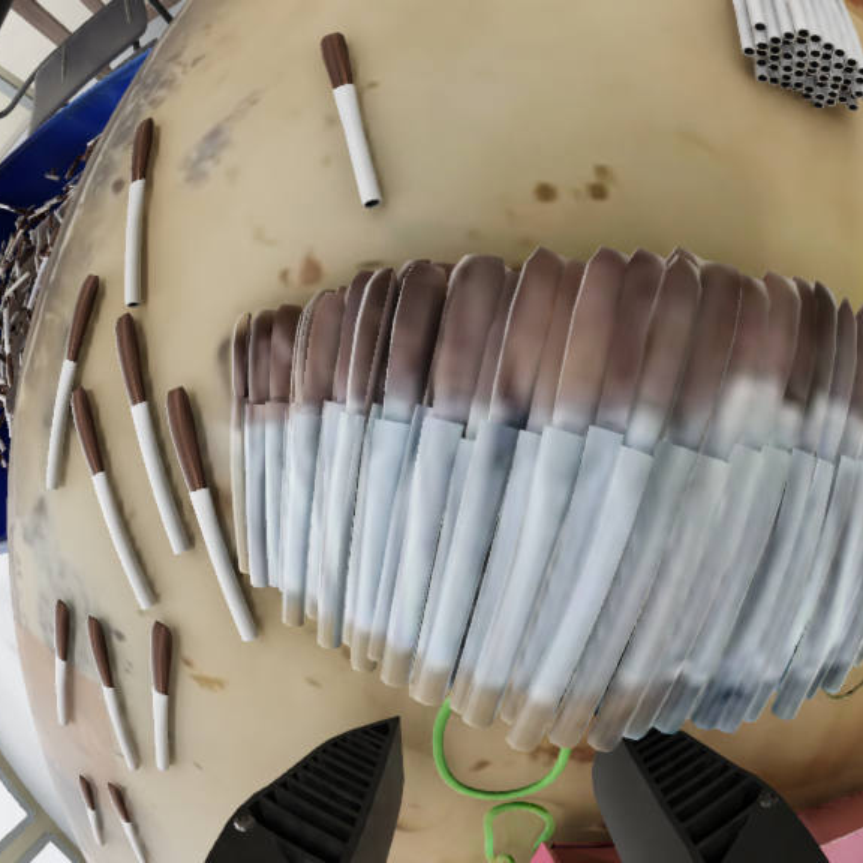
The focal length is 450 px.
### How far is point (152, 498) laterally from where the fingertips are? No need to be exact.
0.09 metres left

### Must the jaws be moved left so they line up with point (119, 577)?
Yes

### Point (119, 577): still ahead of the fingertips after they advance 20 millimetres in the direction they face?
No

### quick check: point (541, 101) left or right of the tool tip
Right

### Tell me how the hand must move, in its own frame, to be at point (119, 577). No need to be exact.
0.11 metres left, 0.04 metres up and 0.01 metres forward

